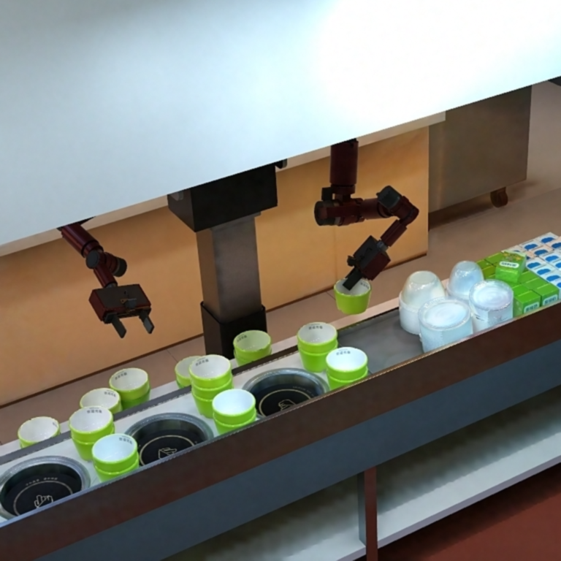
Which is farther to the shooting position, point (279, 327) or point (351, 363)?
point (279, 327)

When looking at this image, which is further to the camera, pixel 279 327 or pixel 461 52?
pixel 279 327

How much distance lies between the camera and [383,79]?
2.194m

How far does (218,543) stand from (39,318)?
5.019 feet

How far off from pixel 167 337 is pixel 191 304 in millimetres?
174

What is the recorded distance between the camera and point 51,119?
1887mm

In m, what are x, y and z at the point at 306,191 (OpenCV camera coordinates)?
(0.111, -0.378, 4.888)

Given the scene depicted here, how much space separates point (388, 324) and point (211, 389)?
0.641 meters

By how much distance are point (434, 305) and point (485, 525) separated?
0.864 m

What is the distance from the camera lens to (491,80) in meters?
2.334

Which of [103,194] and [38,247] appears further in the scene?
[38,247]

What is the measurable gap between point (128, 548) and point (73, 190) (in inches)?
46.09

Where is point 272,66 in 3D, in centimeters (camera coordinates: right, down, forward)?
(-1.4, -38.4, 205.7)

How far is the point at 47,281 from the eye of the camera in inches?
174.91

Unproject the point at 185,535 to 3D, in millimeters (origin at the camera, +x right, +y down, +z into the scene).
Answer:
(-240, 640, 2885)

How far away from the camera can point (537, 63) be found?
237.5cm

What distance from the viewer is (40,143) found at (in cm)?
189.6

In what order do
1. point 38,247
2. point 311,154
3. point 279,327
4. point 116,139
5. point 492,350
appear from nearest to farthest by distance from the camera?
point 116,139, point 492,350, point 38,247, point 311,154, point 279,327

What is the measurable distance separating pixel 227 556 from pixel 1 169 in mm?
1728

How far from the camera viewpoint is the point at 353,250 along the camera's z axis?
5170 millimetres

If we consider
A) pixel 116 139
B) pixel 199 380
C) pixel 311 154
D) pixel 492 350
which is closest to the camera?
pixel 116 139

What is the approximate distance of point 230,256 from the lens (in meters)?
3.493

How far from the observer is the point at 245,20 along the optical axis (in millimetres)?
1988
